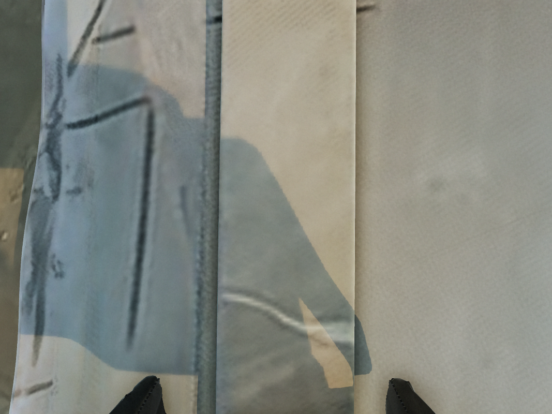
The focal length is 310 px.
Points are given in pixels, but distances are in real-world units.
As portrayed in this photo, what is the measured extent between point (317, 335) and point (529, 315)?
0.225ft

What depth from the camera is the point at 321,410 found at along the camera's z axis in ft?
0.294

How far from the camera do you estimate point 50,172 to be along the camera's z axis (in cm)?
11.0

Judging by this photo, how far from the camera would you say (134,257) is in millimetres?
102

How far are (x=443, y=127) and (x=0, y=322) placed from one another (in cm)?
24.9

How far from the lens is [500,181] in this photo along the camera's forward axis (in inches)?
3.91

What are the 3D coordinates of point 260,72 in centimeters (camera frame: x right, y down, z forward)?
(-0.5, -4.0, 9.2)

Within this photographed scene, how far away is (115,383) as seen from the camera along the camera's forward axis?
0.101m

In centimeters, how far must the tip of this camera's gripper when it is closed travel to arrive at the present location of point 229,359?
1.6

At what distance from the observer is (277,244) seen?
3.58 inches

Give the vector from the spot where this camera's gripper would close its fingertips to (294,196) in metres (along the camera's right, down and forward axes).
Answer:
(0.006, -0.057, 0.001)

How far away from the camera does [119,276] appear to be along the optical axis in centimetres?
10.2

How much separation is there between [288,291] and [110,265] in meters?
0.060

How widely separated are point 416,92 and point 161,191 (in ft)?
0.290

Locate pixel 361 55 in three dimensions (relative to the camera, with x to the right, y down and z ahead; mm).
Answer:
(28, -50, 103)

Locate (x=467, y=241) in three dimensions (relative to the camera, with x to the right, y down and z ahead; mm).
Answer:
(61, 11, 99)

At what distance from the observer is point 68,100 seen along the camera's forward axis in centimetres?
11.0

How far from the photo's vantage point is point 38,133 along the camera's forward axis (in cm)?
18.3

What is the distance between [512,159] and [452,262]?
38 mm

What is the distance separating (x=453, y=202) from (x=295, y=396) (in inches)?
3.01

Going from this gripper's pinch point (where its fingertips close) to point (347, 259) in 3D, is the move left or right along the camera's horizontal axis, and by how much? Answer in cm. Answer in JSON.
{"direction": "right", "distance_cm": 2.1}
